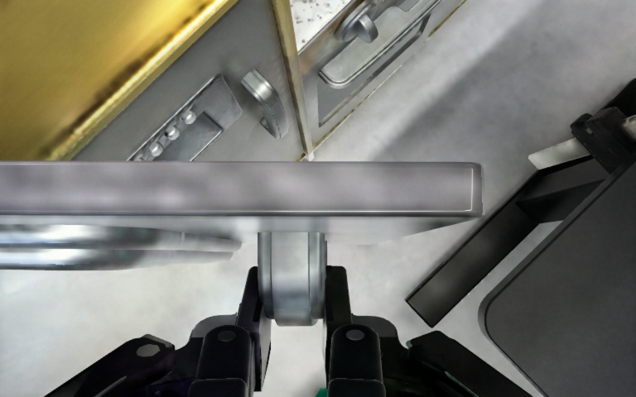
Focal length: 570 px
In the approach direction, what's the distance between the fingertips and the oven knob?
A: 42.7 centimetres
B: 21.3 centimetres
A
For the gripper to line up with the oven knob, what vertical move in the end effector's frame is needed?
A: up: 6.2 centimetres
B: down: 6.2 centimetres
A
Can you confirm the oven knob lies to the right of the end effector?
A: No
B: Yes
B
